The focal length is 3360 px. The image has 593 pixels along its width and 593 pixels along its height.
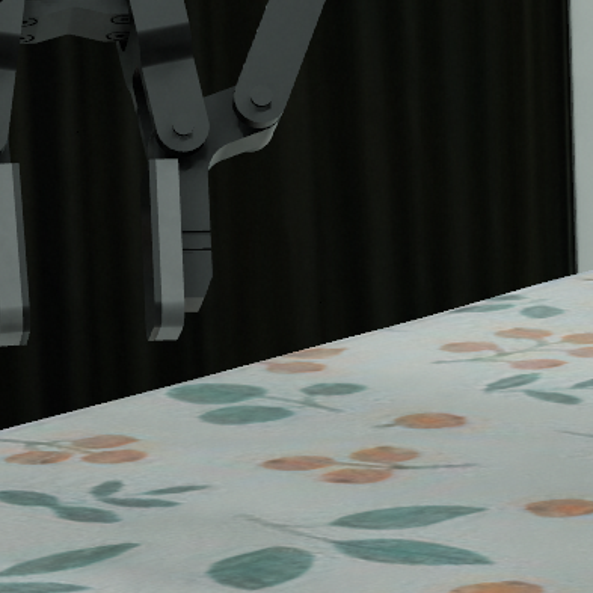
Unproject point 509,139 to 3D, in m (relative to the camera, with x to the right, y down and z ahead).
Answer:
(0.116, -0.086, 1.835)

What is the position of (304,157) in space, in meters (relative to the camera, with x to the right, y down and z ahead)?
(0.004, -0.070, 1.701)

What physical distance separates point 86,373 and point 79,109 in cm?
12.5

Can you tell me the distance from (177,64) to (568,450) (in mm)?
321

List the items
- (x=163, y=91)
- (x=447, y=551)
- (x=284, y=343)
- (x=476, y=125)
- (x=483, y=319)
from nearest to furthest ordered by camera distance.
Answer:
(x=163, y=91)
(x=447, y=551)
(x=483, y=319)
(x=284, y=343)
(x=476, y=125)

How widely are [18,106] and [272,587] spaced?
69.1cm

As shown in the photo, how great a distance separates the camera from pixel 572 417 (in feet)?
3.58

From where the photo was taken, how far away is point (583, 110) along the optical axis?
1.87 metres

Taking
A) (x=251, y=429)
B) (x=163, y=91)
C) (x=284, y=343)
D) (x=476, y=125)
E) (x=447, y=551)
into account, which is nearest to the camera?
(x=163, y=91)

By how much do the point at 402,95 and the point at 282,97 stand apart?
1.01 meters

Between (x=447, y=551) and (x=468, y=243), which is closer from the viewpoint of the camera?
(x=447, y=551)

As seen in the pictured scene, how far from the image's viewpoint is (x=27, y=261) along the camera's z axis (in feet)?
5.10

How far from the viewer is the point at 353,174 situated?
1.73m

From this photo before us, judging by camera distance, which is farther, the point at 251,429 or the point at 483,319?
the point at 483,319

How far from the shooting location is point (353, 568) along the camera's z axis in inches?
35.41

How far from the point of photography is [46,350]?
1.57 m

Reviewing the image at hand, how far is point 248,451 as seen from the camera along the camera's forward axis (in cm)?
105.3

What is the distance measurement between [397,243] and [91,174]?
0.783 feet

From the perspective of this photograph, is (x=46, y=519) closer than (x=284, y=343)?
Yes

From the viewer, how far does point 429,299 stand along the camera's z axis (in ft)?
5.88

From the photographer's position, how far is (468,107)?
180.5cm

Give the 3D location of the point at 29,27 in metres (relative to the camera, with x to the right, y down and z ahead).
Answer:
(-0.061, -0.061, 0.764)

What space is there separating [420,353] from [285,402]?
96 mm
